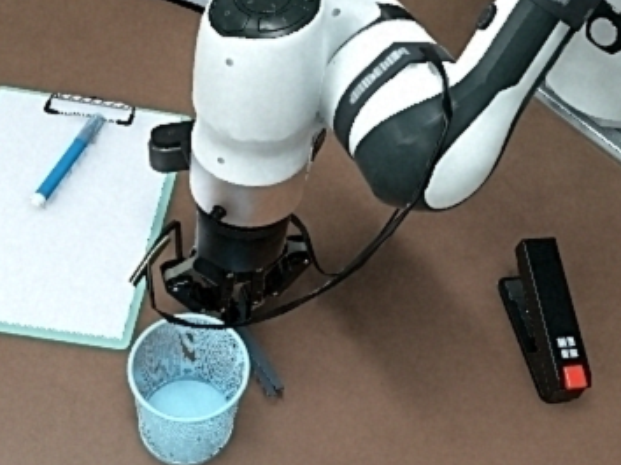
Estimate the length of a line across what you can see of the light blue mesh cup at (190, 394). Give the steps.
True span: about 8.3 cm
Edges: (130, 387), (238, 401)
Span in the image = sqrt((238 - 130)^2 + (401 - 387)^2) = 109 px
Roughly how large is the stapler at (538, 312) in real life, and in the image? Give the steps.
True span: about 15.4 cm
Edges: (520, 242), (563, 403)
Span in the image = sqrt((563 - 520)^2 + (403 - 242)^2) = 167 px
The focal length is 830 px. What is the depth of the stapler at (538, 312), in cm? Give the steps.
Distance = focal length * true span / span in the image = 830 * 15.4 / 167 = 76.5 cm
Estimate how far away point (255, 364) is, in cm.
75.5
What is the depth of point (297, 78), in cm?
52.7
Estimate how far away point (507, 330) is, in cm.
83.5
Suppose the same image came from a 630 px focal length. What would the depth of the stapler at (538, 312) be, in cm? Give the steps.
Distance = focal length * true span / span in the image = 630 * 15.4 / 167 = 58.1 cm
